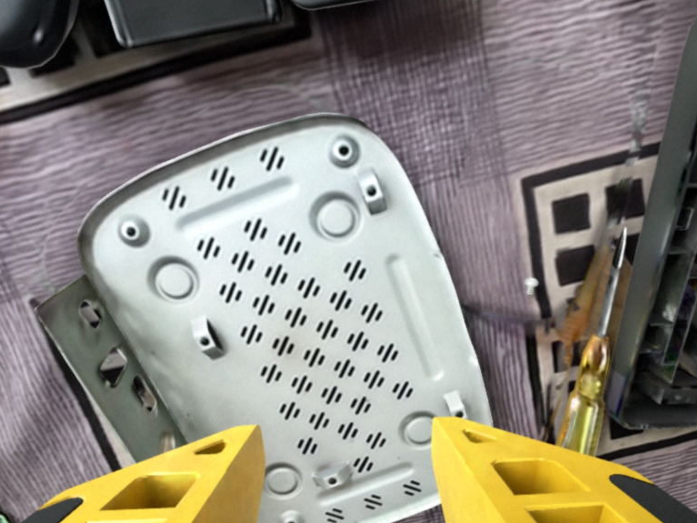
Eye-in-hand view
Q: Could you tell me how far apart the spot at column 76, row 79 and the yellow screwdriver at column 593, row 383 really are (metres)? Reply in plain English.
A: I get 0.218 m.
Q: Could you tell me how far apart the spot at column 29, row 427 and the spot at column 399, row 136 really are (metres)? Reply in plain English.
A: I get 0.186 m.
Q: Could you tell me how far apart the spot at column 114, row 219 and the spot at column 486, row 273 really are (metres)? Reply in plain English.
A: I get 0.138 m.
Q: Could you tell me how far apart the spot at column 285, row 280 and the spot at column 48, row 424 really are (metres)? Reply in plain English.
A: I get 0.116 m.
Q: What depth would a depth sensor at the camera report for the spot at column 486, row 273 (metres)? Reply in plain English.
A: Estimated at 0.151 m.
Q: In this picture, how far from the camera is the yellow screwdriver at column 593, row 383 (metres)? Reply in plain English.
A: It's roughly 0.154 m from the lens.
